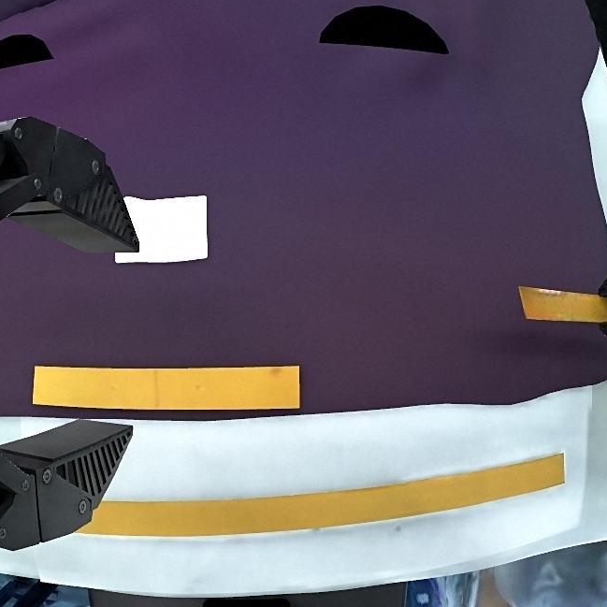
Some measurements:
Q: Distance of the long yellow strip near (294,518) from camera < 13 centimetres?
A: no
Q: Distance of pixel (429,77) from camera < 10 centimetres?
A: no
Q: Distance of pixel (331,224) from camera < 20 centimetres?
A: no
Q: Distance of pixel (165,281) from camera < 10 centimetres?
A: no
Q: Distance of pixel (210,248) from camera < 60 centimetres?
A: yes
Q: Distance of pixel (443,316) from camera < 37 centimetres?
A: yes
